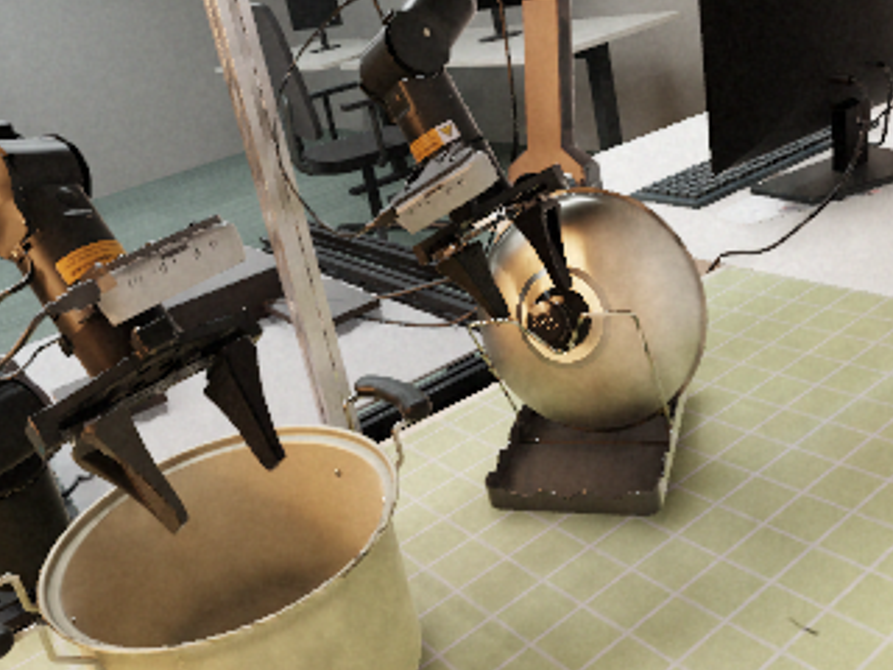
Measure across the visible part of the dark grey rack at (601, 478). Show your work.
Actual size ≈ 13.8 cm
Edges: (574, 332), (587, 513)
Size in the image = √((587 − 574)² + (513 − 332)²) = 181 px
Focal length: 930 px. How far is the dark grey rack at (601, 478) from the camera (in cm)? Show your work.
Depth = focal length × actual size ÷ size in the image = 930 × 13.8 ÷ 181 = 70.9 cm
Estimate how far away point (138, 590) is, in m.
0.651
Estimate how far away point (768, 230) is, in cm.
120.7
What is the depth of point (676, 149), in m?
1.677
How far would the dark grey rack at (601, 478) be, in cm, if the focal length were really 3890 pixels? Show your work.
Depth = focal length × actual size ÷ size in the image = 3890 × 13.8 ÷ 181 = 296.6 cm
